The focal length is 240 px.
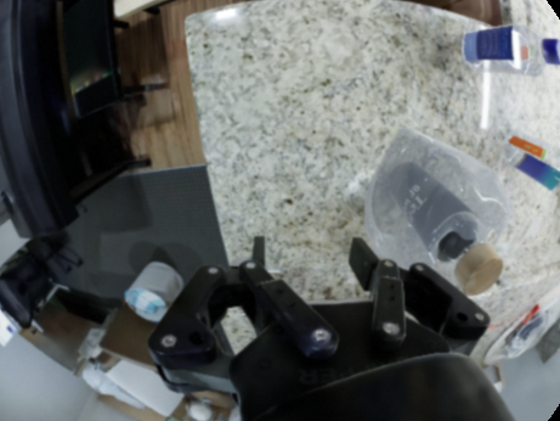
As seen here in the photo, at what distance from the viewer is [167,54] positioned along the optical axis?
1.04 m

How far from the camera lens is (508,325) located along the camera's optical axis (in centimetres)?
38.4

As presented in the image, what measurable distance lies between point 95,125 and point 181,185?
70.7 centimetres

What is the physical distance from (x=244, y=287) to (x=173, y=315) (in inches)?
1.68

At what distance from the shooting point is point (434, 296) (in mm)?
100

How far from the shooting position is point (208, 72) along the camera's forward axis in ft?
1.00

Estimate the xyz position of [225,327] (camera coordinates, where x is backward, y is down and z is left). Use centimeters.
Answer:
(-40.2, 21.8, 10.0)

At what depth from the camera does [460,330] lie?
0.07m

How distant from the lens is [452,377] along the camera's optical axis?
0.099 ft

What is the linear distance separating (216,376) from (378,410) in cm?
5.4

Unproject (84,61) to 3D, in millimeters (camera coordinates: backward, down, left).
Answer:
(-622, -625, 801)

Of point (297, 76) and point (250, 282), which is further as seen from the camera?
point (297, 76)

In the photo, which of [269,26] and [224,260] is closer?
[269,26]

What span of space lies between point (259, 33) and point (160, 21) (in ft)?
4.01

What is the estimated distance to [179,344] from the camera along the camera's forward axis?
6.4cm

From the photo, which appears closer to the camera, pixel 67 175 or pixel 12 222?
pixel 12 222

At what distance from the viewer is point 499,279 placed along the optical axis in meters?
0.35
